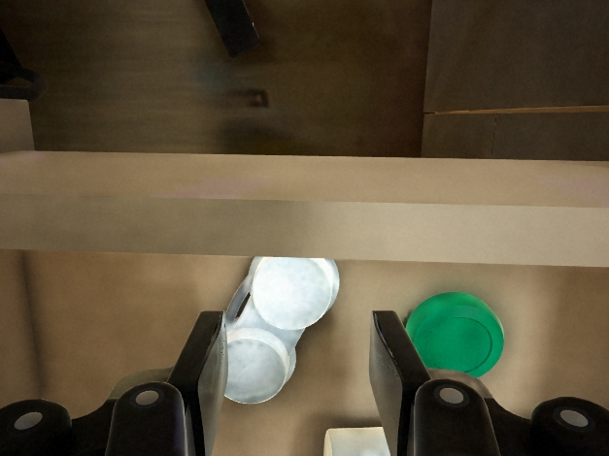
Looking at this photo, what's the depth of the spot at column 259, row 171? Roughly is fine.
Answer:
Around 4 inches.
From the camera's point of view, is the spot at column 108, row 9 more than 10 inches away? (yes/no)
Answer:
yes
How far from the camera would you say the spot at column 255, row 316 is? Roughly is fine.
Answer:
Maybe 6 inches.
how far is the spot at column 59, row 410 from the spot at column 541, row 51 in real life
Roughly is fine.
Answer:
The distance is about 15 inches.
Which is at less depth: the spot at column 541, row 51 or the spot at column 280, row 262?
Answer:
The spot at column 280, row 262 is in front.
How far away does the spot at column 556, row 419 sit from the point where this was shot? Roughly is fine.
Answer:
Maybe 3 inches.
